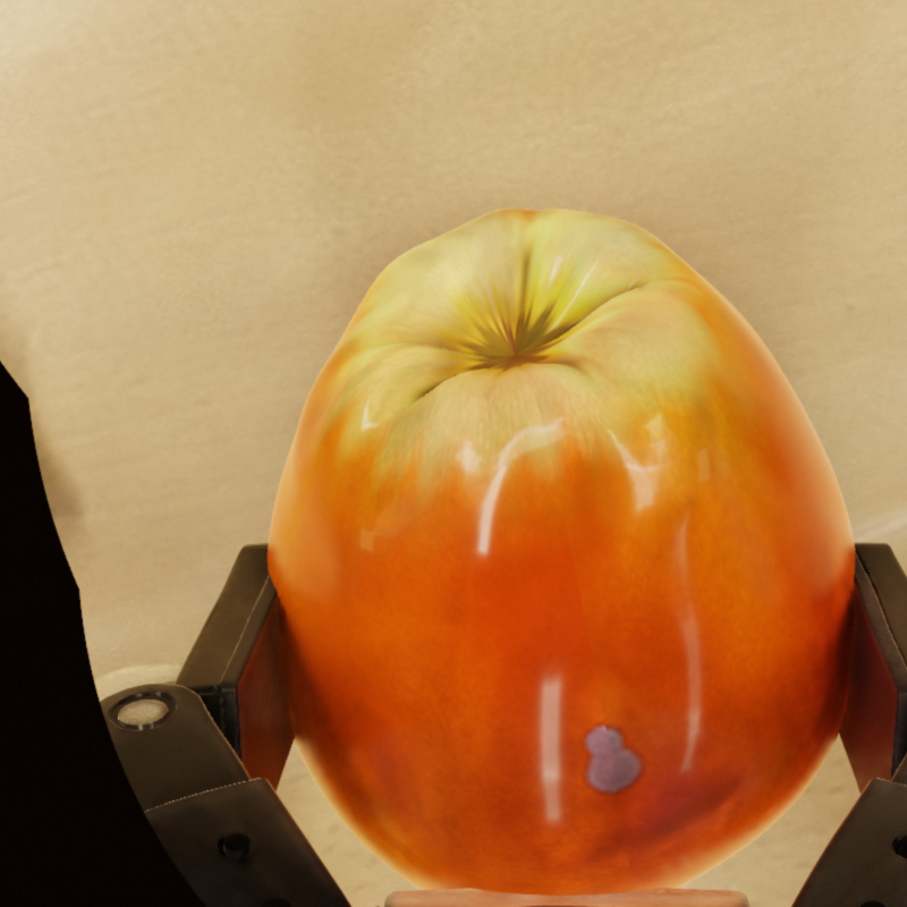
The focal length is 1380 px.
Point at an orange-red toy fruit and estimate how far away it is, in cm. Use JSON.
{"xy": [569, 643], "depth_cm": 13.8}
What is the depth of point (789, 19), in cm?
20.2
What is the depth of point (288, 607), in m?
0.16
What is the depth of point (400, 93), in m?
0.21
